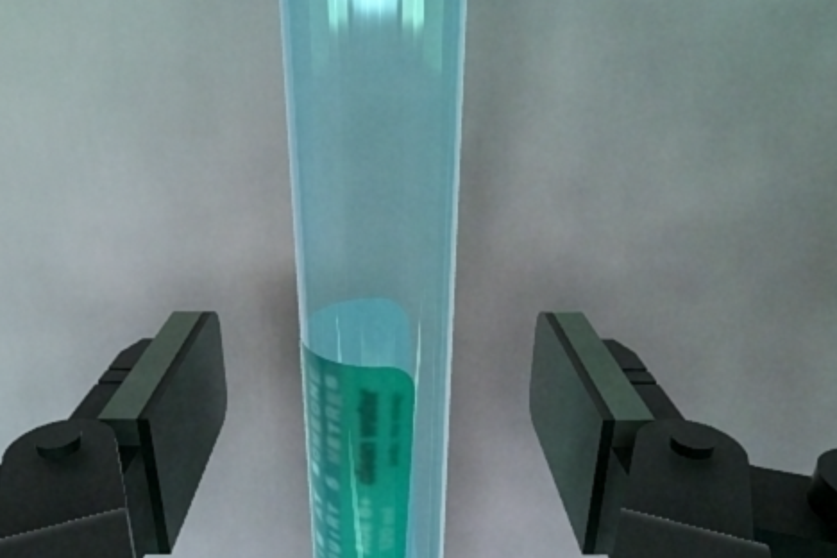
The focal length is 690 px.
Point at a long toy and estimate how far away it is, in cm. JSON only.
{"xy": [374, 537], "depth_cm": 13.3}
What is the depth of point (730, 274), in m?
0.146
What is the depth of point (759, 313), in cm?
15.0
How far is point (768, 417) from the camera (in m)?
0.160
